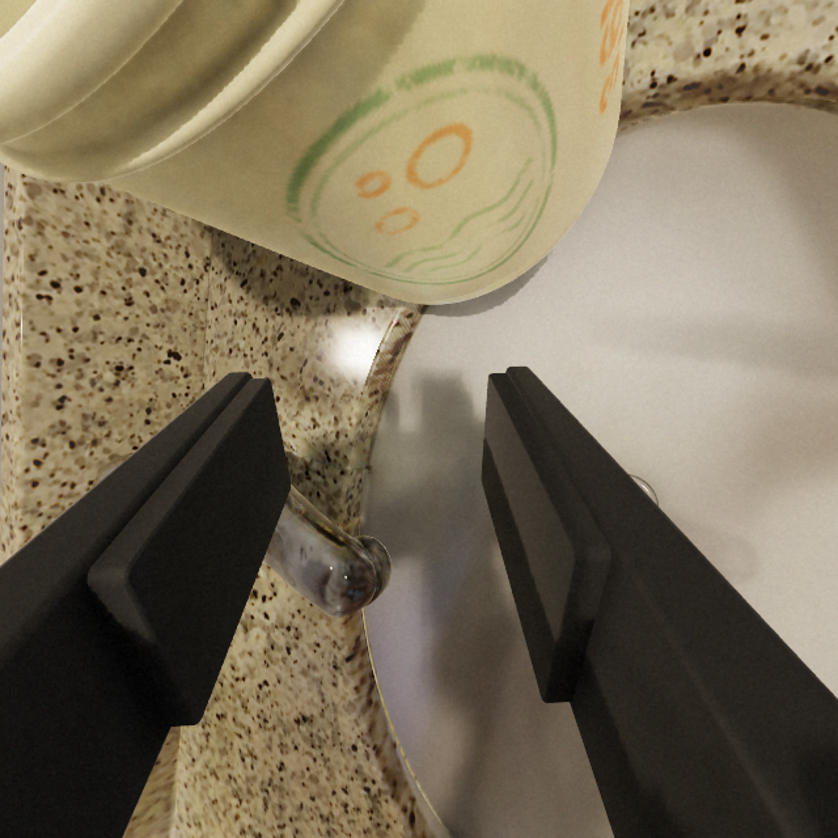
**Question:** Which way to the chrome tap at (334, 557) from the tool tip, left or right?
**Answer:** left

**Question:** Find how much the chrome tap at (334, 557) is above or below the end effector axis, per the wrist camera.
**Answer:** down: 0.08 m

**Question:** In order to align with the surface at (651, 317), should the arm translate left or right?
**Answer:** right

**Question:** Along the approach axis only, how far from the fingertips to the chrome tap at (334, 557)?
**Answer:** 0.05 m

